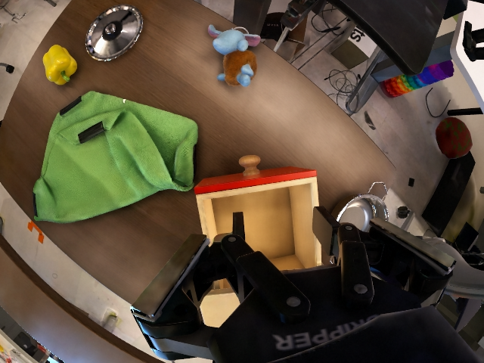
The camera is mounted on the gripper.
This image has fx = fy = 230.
> Exercise: find the lateral displacement from the fingertips to the silver pot lid at pixel x=114, y=26. Measure in cm. Use signs: + is right.
-20.3
> How far should the hand move laterally to line up with the green cloth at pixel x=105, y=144 in cm? Positive means right.
-20.8
> Looking at this frame, how far are the fingertips from the spot at pixel x=322, y=122 in cm?
18.3
